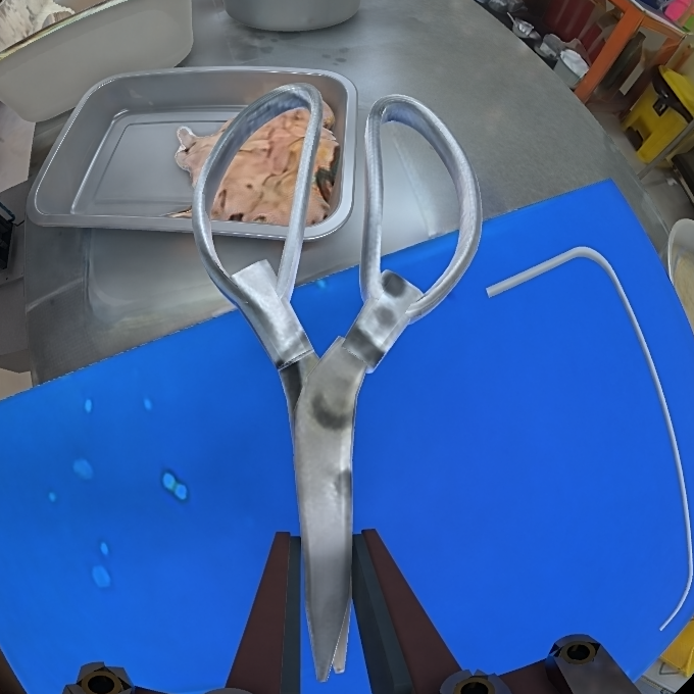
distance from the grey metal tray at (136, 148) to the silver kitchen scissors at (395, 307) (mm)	367
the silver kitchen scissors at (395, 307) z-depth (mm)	105
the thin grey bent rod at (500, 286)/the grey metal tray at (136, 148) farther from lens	grey metal tray
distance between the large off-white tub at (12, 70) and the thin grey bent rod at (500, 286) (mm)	525
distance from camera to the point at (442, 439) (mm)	186
